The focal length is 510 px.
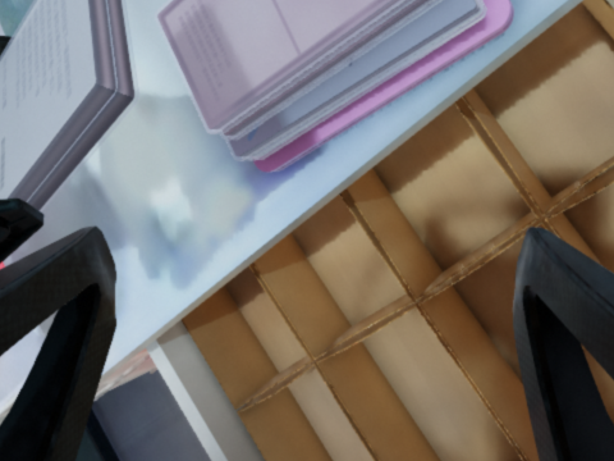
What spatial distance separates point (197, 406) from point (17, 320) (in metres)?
0.426

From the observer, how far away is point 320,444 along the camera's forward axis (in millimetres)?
549

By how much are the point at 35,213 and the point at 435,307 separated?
297 millimetres

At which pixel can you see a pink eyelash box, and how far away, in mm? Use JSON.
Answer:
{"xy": [234, 64], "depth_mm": 257}

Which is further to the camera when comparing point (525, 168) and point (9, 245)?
point (525, 168)

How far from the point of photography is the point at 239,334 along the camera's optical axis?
1.826 feet

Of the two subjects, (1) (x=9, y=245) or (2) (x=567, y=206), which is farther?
(2) (x=567, y=206)

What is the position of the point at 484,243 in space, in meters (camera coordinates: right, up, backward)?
(0.154, -0.012, -0.430)

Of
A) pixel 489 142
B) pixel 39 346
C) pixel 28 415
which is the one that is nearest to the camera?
pixel 28 415

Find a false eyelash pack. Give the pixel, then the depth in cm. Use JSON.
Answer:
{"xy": [310, 106], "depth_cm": 26.7}

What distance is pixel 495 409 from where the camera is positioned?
37.4cm

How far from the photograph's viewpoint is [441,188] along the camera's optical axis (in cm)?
44.0

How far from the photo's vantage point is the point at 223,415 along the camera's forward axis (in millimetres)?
493

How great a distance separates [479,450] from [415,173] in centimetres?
26.1

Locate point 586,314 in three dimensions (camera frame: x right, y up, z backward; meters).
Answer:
(0.043, -0.013, -0.075)

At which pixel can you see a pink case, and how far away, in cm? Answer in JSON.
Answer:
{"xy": [352, 113], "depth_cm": 28.7}

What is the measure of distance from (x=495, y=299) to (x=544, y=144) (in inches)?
5.41

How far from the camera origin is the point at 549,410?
89 mm

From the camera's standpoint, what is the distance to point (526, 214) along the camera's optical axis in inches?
16.07

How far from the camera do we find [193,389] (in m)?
0.487
